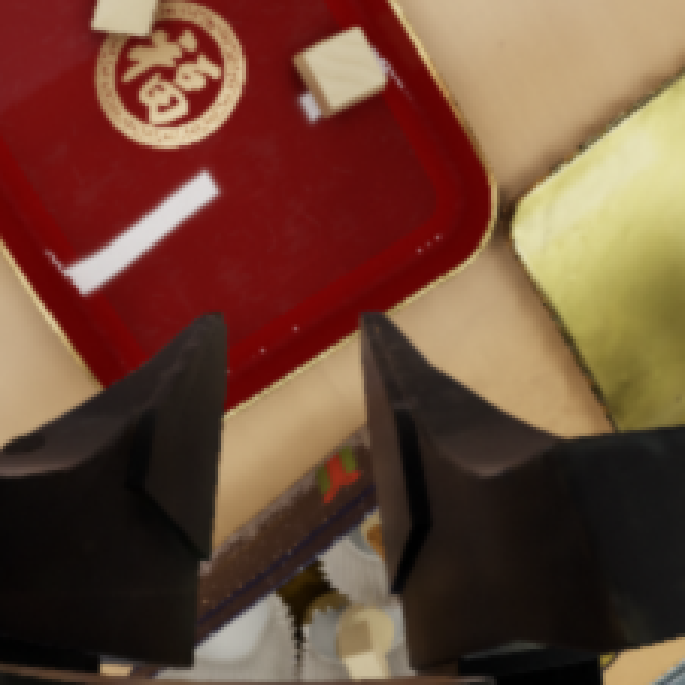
depth from camera for the white chocolate cube at [362, 77]
Measure in centimetres. A rough figure will do.

approx. 21 centimetres

What distance is pixel [289, 462] from the camera at, in centimetres? A rough figure will do.

approx. 27 centimetres

Tell me the distance from the viewpoint to pixel [134, 383]. Measure in centimetres. A rough figure will do.

approx. 10 centimetres

From the camera's point of view, is pixel [537, 46] more than 10 centimetres away?

yes

Pixel [522, 74] is how far from the camera, in centimetres? A rough figure will do.

approx. 23 centimetres

Along the viewing direction, how far away is pixel [86, 410], in centimetres? A rough figure will do.

approx. 9 centimetres

Which one is more distant from the lens: pixel [116, 395] or pixel [128, 174]?

pixel [128, 174]

Please estimate how far the white chocolate cube at [362, 77] lies from pixel [116, 395]. Measure in centimetres. A rough figure will do.

approx. 16 centimetres

